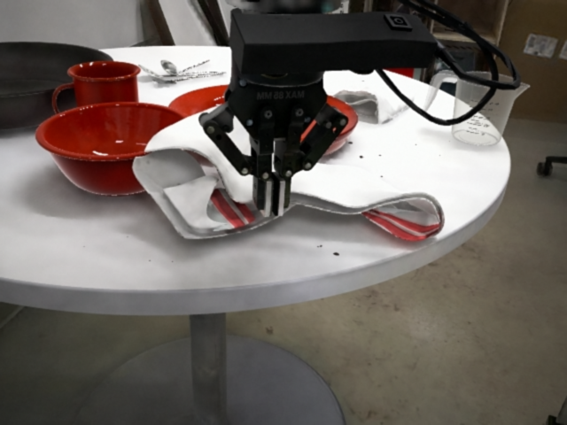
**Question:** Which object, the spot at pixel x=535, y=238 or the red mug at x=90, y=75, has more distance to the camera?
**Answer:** The spot at pixel x=535, y=238.

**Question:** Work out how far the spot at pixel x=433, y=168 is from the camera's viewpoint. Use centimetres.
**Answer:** Approximately 68.3 centimeters.

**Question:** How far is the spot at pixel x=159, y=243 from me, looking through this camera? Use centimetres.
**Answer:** Approximately 50.4 centimeters.

